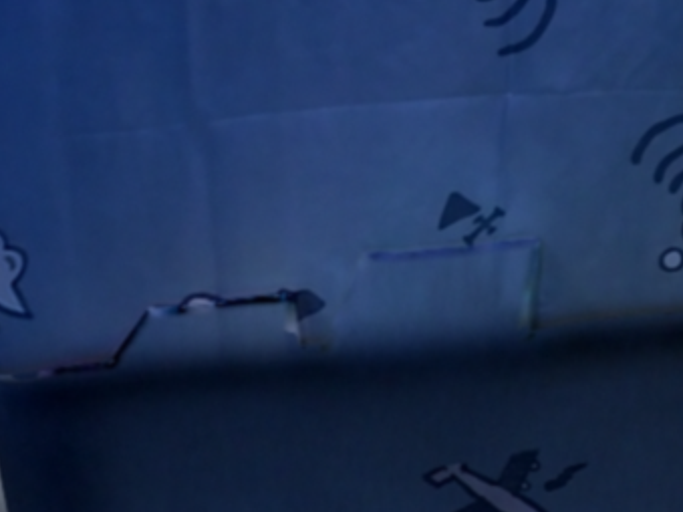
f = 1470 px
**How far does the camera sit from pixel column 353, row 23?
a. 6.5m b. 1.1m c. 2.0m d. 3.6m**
b

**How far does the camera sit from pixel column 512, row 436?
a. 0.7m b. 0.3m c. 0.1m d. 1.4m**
d

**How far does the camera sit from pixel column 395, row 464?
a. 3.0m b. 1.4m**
b

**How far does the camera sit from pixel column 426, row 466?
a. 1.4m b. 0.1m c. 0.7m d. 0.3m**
a

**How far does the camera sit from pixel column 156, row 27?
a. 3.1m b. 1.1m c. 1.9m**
b

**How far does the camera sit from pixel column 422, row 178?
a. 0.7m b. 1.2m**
b

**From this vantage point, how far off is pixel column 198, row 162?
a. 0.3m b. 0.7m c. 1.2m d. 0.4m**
c

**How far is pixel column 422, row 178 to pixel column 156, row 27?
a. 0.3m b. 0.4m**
a

